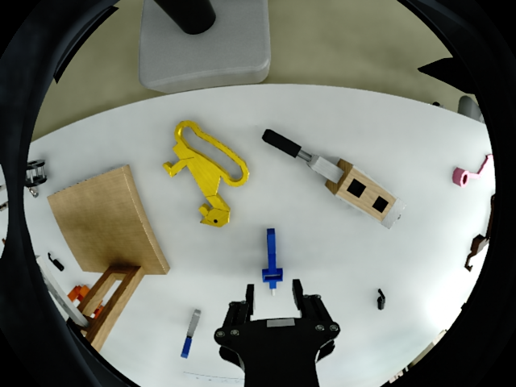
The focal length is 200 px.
Operator: Tell me how far the end effector's fingertips are from the blue grey bar at pixel column 190, row 334. In millimetres, please. Just the number.
Robot: 167
Operator: alignment move for pixel column 119, row 263 in millimetres?
Robot: left by 183, up by 8
Operator: What is the two-direction offset between the gripper axis and pixel column 77, row 292 in millimetres?
Robot: left by 347, down by 94
Operator: Pixel column 86, row 265 left of the gripper? Answer yes or no.
Robot: Yes.
Operator: how far till the fingertips are even with pixel column 86, row 265
In millimetres, please. Just the number.
Robot: 9
Operator: Tell me the along-axis distance from the gripper's tips to pixel column 119, row 263. In millimetres, please. Just the number.
Robot: 7
